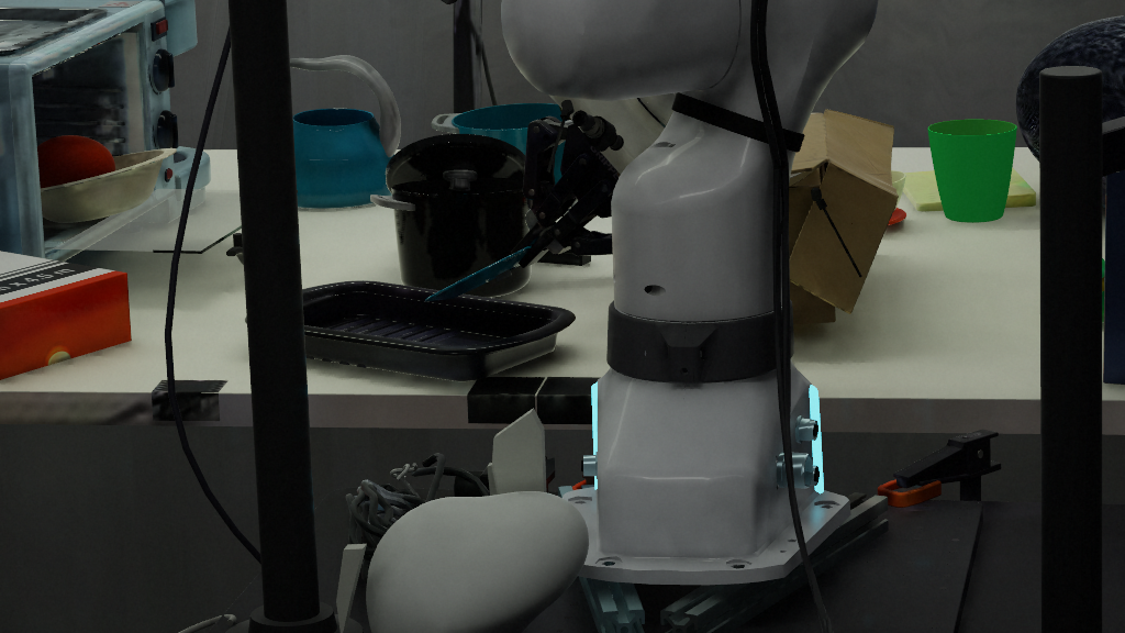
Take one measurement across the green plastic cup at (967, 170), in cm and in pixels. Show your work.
True span ≈ 6.8 cm
Edge pixels: (933, 170), (1011, 170)
Span in pixels = 1011 - 933 = 78 px
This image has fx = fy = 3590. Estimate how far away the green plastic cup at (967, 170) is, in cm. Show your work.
Depth = focal length × true span / span in pixels = 3590 × 6.8 / 78 = 313.0 cm
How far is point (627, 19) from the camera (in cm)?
216.9
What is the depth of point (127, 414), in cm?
268.0
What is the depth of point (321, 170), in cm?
327.3
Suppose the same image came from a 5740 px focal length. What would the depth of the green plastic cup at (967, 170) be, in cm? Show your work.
Depth = focal length × true span / span in pixels = 5740 × 6.8 / 78 = 500.4 cm
